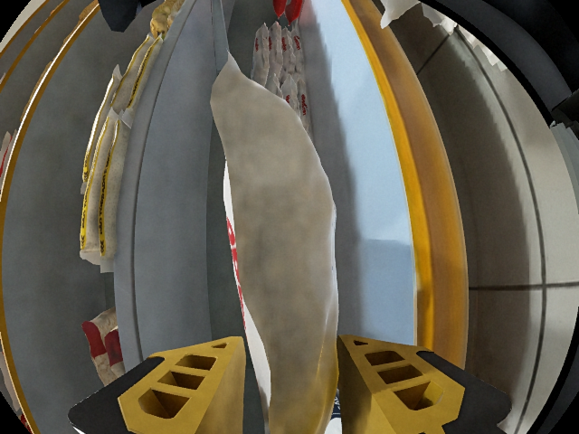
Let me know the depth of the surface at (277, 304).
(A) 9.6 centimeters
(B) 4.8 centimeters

(B) 4.8 centimeters

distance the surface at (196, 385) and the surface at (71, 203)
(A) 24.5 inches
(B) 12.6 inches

(A) 24.5 inches

